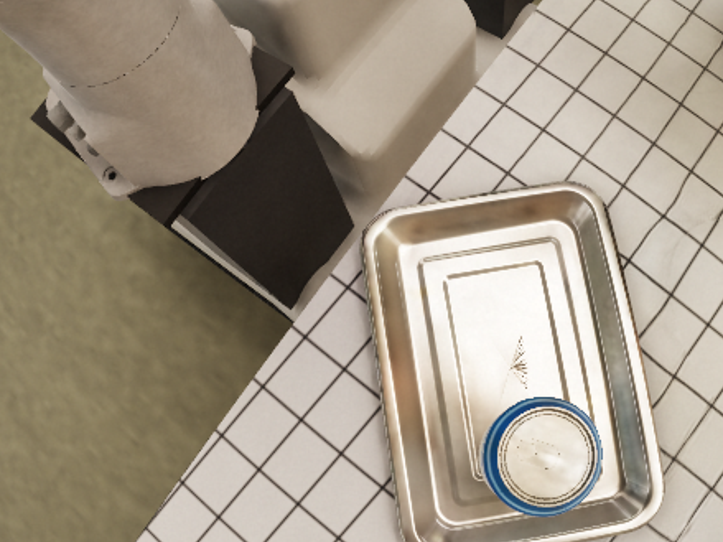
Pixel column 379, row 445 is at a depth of 453 mm.
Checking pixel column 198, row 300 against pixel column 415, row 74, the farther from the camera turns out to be pixel column 198, row 300.
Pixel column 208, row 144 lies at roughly 502 mm from the camera.
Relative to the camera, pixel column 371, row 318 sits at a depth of 463 mm.
